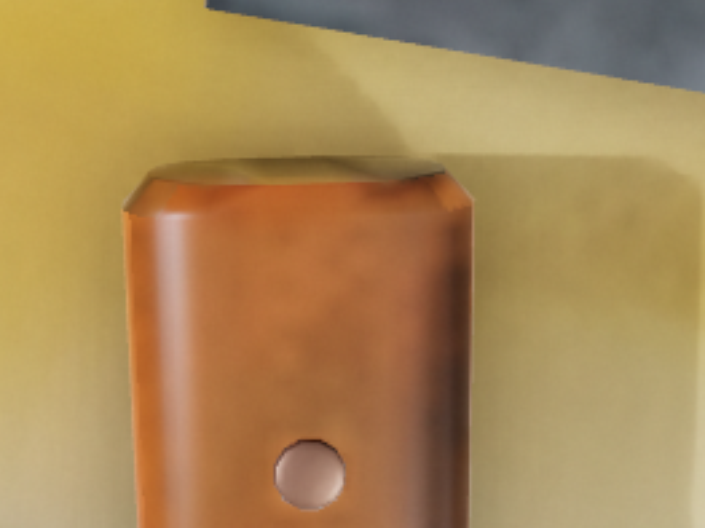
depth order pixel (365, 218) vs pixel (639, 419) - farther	pixel (639, 419)
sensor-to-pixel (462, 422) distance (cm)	16.5
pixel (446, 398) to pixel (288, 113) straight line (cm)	2.9
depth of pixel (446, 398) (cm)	16.3
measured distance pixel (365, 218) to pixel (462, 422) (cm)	1.9
